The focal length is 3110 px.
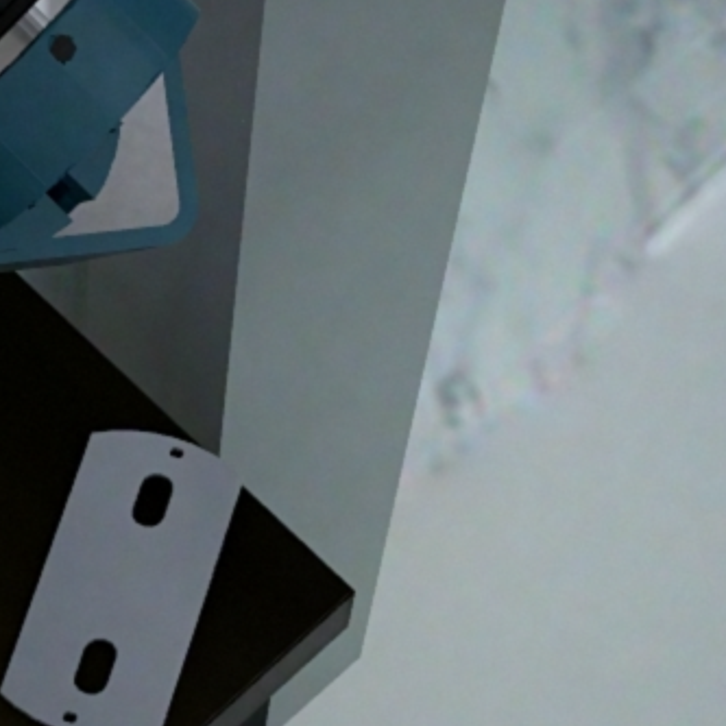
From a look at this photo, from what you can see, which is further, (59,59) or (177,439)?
(177,439)

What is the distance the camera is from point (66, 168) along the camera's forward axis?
48.1cm

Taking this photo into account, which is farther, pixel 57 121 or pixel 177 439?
pixel 177 439

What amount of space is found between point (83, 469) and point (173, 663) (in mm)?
61

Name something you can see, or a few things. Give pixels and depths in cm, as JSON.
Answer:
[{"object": "light grey mounting plate", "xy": [81, 596], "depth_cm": 81.7}]

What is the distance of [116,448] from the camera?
32.97 inches

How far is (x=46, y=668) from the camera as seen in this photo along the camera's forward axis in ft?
2.646

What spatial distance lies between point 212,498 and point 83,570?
0.131 ft

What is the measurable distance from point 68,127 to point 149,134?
0.182 m

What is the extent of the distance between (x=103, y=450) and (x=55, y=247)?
0.622ft

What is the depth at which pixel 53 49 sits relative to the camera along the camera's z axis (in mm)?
478

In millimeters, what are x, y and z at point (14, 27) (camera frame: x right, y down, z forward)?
(-53, -51, 477)

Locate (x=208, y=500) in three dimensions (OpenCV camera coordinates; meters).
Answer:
(-0.041, 0.037, 0.833)

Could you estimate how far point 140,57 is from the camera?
1.589 ft

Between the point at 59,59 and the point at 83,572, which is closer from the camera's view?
the point at 59,59

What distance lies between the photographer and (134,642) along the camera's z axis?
81.2cm

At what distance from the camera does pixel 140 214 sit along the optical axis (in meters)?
0.660

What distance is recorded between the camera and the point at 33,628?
81.1 centimetres
